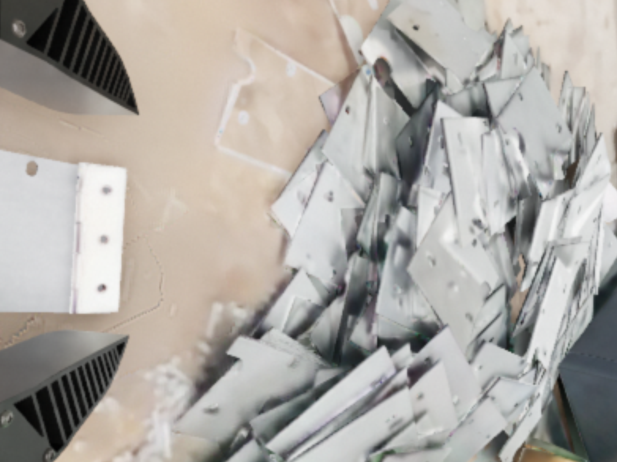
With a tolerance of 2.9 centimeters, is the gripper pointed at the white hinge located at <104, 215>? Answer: Yes
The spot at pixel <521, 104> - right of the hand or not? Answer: Yes
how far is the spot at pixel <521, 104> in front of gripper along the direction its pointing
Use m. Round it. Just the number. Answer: 0.15
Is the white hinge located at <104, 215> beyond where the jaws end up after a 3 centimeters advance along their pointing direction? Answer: No
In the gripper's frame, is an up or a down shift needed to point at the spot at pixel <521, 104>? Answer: up
